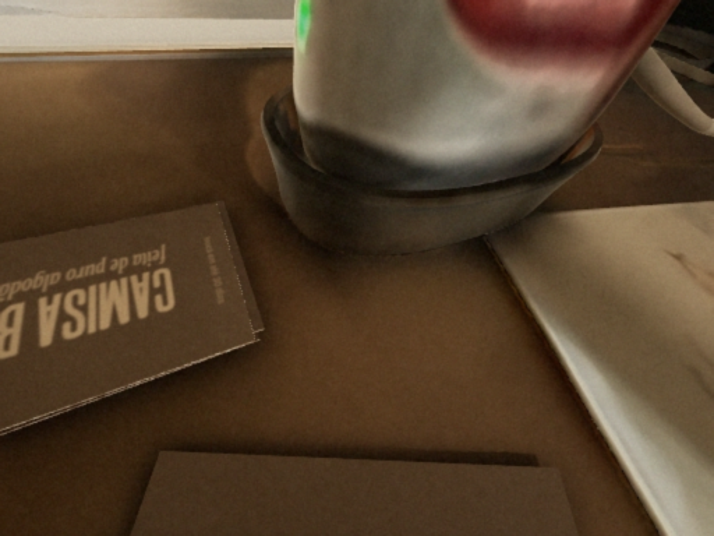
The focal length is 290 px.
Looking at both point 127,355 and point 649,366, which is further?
point 649,366

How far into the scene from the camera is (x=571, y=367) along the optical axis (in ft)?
0.279

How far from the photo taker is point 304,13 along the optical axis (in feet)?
0.203

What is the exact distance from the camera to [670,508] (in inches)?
2.68

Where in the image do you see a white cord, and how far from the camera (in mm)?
(656,85), 113 mm

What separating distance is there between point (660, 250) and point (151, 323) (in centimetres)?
18.4

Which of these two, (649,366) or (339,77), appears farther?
(649,366)

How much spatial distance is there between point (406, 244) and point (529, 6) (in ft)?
0.199

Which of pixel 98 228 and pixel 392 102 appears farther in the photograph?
pixel 98 228

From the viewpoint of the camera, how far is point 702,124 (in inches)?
4.91

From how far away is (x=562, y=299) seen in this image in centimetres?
9.9

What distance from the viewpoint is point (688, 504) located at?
0.227ft

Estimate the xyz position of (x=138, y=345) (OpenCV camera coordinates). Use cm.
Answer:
(-5.1, 1.8, 6.8)

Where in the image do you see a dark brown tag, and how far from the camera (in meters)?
(89, 303), 0.071 meters

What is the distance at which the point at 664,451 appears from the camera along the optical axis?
0.247 feet

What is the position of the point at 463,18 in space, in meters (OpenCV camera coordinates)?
(0.019, -0.045, 0.052)

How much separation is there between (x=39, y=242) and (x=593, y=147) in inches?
6.89

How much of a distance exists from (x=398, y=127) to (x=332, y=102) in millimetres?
16

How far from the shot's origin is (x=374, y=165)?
0.076m
